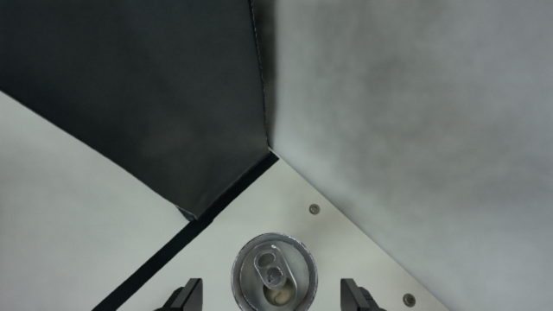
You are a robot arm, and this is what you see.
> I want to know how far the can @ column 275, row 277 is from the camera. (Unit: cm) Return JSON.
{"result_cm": 18}
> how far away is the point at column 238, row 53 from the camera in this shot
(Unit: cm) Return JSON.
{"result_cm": 19}
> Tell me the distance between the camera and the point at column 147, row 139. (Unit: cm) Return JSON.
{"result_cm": 20}
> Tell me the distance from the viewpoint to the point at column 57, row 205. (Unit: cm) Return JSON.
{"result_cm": 36}
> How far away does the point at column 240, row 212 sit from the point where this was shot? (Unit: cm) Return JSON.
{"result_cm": 35}
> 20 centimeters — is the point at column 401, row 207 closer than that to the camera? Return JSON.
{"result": false}
